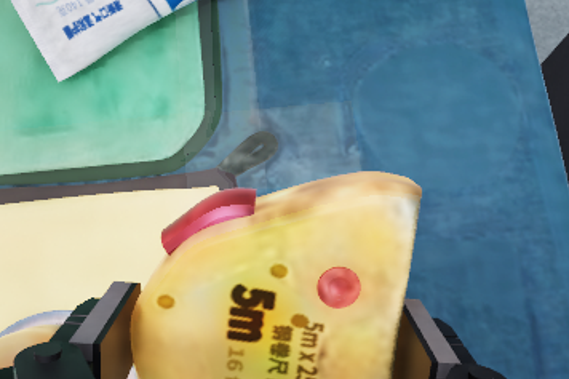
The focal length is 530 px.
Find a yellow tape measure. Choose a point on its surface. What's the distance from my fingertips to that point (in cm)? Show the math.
Where the fingertips would meet: at (266, 320), depth ≈ 15.2 cm
Yellow tape measure: at (306, 365), depth ≈ 13.6 cm
Ahead = object depth − fingertip depth = 13.6 − 15.2 = -1.6 cm
Right of the fingertips ≈ 1.1 cm
Down from the fingertips ≈ 0.8 cm
Straight-line distance = √(ahead² + right² + down²) = √((-1.6)² + 1.1² + 0.8²) = 2.1 cm
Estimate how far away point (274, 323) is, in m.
0.133
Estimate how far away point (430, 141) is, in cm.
32.1
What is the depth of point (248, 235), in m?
0.127
